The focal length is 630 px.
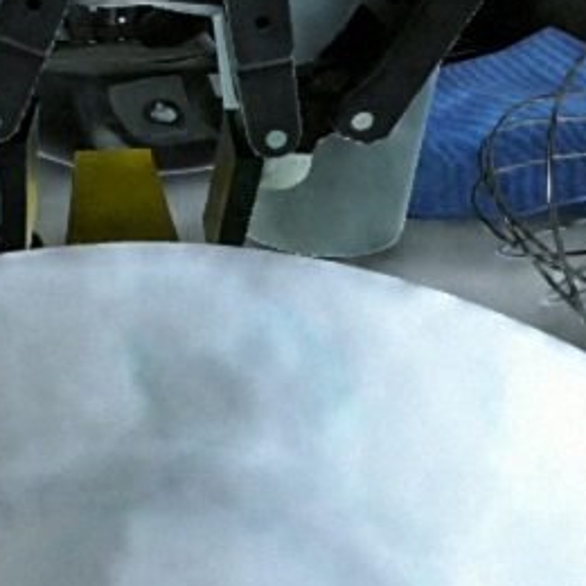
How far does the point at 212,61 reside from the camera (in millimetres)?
297

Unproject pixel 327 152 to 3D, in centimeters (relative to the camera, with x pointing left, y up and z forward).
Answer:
(-1.0, 4.3, 18.9)

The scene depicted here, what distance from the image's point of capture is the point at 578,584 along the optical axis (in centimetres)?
9.1

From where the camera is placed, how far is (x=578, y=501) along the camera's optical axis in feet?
0.306

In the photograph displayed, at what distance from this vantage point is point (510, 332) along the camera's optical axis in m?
0.103

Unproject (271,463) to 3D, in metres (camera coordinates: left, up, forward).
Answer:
(0.005, -0.026, 0.116)

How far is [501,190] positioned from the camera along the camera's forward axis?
25.7cm

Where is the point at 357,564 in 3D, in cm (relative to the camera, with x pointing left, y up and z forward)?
(-0.7, -3.6, 10.6)

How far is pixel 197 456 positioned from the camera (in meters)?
0.117

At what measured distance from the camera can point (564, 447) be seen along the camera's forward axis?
0.096 meters

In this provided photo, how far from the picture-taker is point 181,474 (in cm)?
11.5

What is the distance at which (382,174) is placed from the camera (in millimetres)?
198
